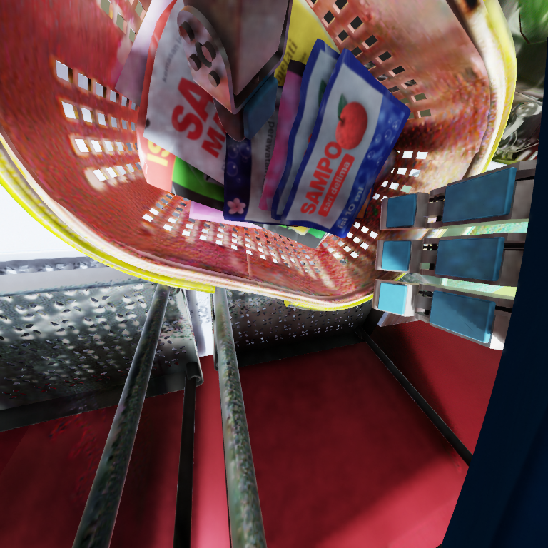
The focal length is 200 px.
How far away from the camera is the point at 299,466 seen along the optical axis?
0.276m

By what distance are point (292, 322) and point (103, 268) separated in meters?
0.301

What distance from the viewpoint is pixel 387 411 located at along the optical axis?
0.358 metres

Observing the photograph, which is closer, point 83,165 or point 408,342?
point 83,165

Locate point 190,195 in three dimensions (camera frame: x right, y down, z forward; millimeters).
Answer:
(-62, -58, 145)

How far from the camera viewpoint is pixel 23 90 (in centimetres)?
7.1

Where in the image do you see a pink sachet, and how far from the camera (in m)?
(287, 105), 0.113 m

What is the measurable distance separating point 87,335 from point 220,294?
6.45 inches

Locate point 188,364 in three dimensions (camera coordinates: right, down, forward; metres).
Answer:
(-0.132, 0.140, 0.303)

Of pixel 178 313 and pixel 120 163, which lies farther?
pixel 178 313

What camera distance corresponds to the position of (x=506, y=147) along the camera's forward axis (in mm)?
1092

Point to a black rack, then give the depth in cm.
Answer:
(65, 399), 26.6 cm

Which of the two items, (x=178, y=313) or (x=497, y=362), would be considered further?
(x=497, y=362)

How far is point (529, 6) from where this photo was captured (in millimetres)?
707

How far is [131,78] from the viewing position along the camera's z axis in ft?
0.375

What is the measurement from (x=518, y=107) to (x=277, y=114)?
161.4 cm

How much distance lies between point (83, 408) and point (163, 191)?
0.307 meters

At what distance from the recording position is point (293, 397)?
0.354 m

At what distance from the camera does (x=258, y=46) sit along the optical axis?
2.56 inches
